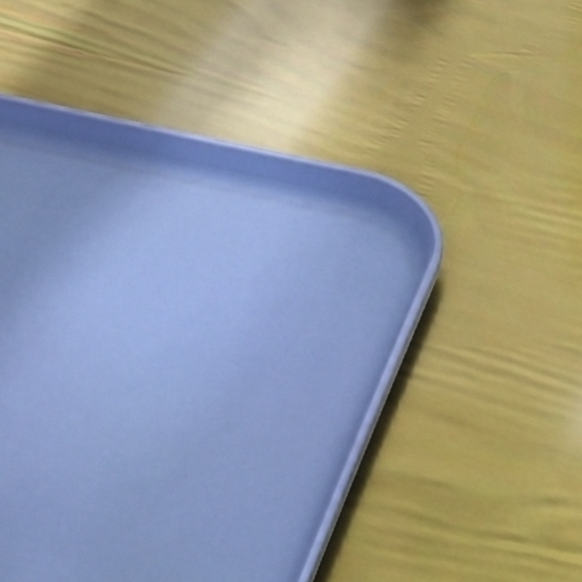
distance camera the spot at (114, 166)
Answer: 78.6 centimeters.
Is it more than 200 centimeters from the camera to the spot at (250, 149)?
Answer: No.
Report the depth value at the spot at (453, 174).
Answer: 79.1 centimeters.
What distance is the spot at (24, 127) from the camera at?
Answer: 79.3 centimeters.
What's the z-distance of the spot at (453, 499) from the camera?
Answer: 69.3 centimeters.
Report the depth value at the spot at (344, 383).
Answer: 71.9 centimeters.
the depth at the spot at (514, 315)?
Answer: 74.5 centimeters.
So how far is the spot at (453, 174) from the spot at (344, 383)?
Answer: 10.1 centimeters.
